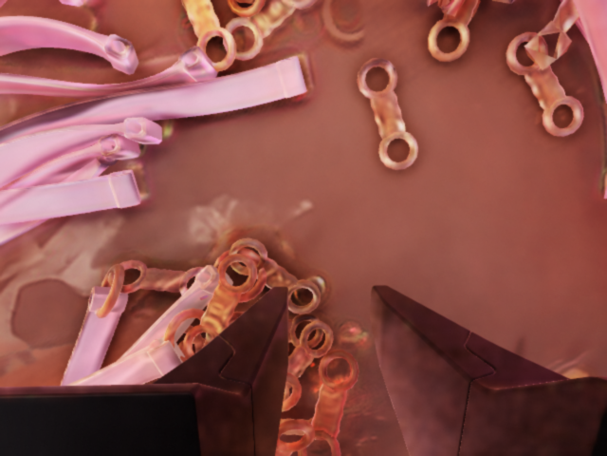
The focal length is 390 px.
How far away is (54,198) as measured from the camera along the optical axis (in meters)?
0.20

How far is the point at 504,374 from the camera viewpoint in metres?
0.06

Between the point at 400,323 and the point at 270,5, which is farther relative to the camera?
the point at 270,5

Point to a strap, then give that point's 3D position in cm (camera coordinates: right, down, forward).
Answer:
[45, 28], at (-12.0, -9.3, 18.4)

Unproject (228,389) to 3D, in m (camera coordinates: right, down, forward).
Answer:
(-0.011, 0.023, 0.056)

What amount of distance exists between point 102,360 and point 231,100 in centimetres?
16.5

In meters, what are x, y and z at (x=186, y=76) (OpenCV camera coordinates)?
(-0.058, -0.075, 0.194)

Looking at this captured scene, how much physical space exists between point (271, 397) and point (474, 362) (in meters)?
0.04

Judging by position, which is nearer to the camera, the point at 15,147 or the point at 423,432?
the point at 423,432

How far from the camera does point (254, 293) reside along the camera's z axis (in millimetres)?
209

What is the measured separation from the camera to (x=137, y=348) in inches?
7.86

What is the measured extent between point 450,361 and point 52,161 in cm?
20.6

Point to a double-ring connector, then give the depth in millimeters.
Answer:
[381,110], 207 millimeters

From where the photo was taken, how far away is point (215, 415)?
0.04 metres

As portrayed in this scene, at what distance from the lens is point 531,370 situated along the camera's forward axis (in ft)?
0.20

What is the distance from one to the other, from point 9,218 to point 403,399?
209 mm

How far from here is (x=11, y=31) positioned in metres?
0.18

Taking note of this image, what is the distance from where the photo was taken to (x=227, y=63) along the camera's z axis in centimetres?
19.7
